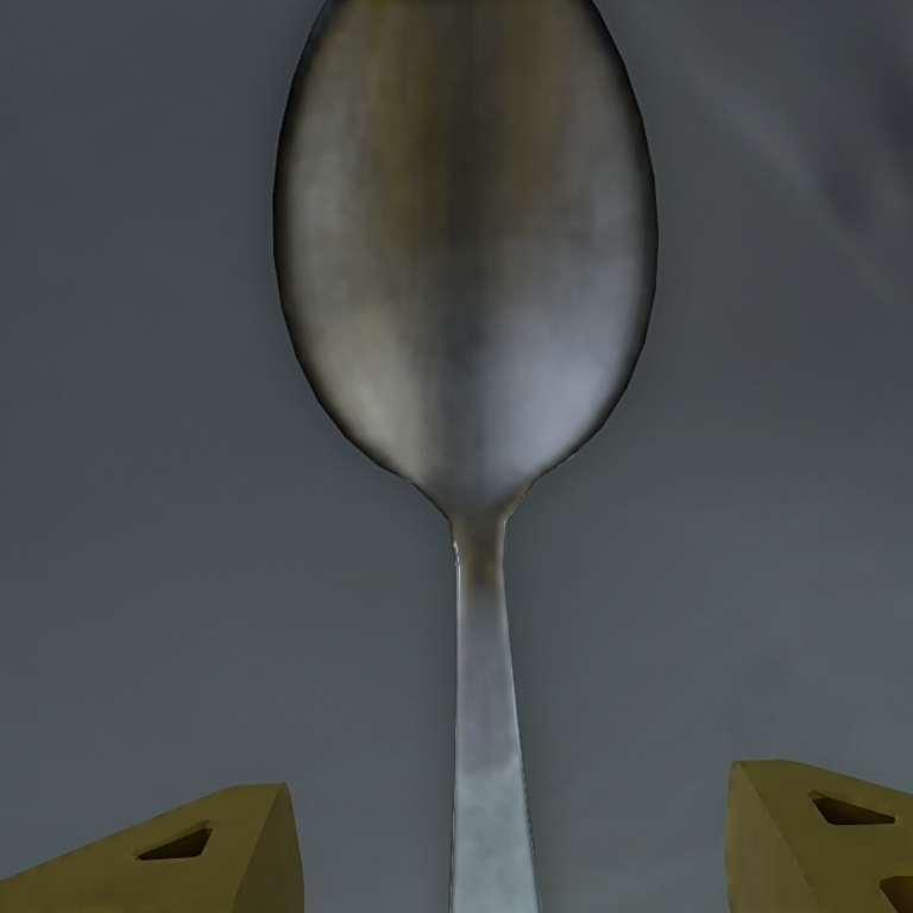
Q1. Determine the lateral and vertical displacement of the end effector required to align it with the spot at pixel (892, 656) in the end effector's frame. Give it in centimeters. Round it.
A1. 5 cm right / 2 cm down.

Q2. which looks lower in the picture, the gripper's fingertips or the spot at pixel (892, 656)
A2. The gripper's fingertips.

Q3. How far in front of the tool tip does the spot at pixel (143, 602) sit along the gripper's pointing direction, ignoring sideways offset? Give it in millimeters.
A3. 48 mm.

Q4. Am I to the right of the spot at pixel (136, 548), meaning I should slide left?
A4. Yes.

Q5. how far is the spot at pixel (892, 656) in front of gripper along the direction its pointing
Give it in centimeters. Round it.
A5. 4 cm.

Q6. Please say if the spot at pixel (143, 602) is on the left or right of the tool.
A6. Left.

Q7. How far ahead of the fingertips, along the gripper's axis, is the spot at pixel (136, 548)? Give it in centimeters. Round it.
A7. 5 cm.

